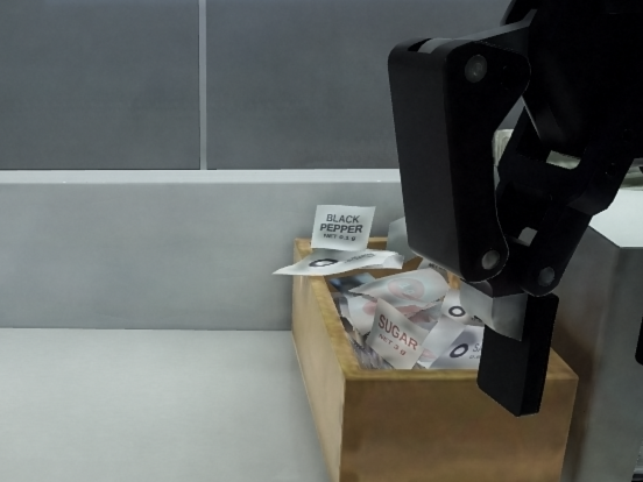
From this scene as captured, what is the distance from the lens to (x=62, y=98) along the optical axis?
44.7 centimetres

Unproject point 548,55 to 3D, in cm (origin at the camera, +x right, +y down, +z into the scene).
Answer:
(5.3, -4.4, 20.0)

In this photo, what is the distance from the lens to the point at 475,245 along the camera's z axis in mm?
201

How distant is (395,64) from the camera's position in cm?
20.3

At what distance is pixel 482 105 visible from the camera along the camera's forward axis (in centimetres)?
19.1

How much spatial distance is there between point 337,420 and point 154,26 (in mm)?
251

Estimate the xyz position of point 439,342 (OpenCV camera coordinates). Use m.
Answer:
(0.050, 0.044, 0.343)

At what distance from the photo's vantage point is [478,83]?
0.619 ft

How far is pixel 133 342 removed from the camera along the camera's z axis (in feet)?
1.511

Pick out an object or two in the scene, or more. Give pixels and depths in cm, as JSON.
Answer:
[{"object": "sugar packet", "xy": [404, 352], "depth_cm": 33.0}, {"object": "white packet", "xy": [390, 289], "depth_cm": 39.5}]

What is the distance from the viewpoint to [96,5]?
43.4cm

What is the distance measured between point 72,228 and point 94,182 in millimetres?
32

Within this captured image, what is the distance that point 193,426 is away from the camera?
1.220ft

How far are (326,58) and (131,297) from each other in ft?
0.599

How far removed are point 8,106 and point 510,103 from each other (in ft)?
1.122
